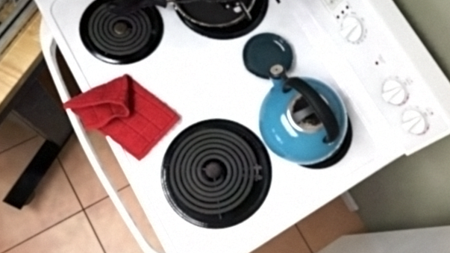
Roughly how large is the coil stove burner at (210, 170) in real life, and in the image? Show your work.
Physical size ≈ 18.6 cm
Endpoints: (170, 162), (253, 179)
Size in the image = √((253 − 170)² + (179 − 162)²) = 85 px
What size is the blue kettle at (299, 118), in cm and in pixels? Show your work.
Physical size ≈ 19.7 cm
Endpoints: (260, 104), (344, 135)
Size in the image = √((344 − 260)² + (135 − 104)²) = 90 px
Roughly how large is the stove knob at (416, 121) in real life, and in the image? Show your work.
Physical size ≈ 4.8 cm
Endpoints: (403, 119), (425, 123)
Size in the image = √((425 − 403)² + (123 − 119)²) = 22 px
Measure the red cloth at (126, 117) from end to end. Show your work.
Physical size ≈ 18.7 cm
Endpoints: (90, 88), (157, 143)
Size in the image = √((157 − 90)² + (143 − 88)²) = 87 px
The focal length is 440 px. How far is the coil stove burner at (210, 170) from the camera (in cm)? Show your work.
Depth = focal length × physical size / size in the image = 440 × 18.6 / 85 = 96.3 cm
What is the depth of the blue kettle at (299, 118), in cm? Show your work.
Depth = focal length × physical size / size in the image = 440 × 19.7 / 90 = 96.3 cm
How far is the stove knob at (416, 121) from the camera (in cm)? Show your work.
Depth = focal length × physical size / size in the image = 440 × 4.8 / 22 = 96.0 cm
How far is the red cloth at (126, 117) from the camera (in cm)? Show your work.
Depth = focal length × physical size / size in the image = 440 × 18.7 / 87 = 94.6 cm
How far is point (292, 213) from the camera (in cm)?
99.0
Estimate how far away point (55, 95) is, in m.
1.878
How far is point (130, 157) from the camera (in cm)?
96.9
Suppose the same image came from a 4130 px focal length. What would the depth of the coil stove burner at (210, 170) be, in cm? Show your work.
Depth = focal length × physical size / size in the image = 4130 × 18.6 / 85 = 903.7 cm
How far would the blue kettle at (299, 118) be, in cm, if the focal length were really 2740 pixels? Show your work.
Depth = focal length × physical size / size in the image = 2740 × 19.7 / 90 = 599.8 cm
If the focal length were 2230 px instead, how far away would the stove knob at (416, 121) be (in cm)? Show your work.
Depth = focal length × physical size / size in the image = 2230 × 4.8 / 22 = 486.5 cm
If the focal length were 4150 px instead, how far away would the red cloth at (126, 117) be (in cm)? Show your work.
Depth = focal length × physical size / size in the image = 4150 × 18.7 / 87 = 892.0 cm
